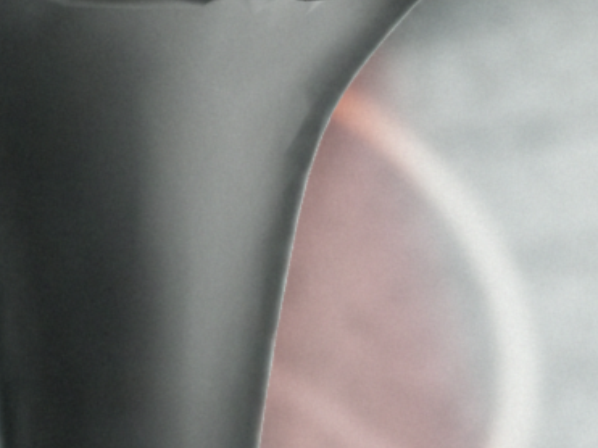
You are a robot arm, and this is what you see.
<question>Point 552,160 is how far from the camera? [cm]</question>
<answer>13.8 centimetres</answer>
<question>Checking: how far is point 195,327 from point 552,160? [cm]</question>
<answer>3.9 centimetres</answer>
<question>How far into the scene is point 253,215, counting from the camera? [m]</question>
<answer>0.113 metres</answer>
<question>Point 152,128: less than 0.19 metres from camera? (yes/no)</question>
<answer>yes</answer>
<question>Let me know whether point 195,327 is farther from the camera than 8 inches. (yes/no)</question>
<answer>no</answer>
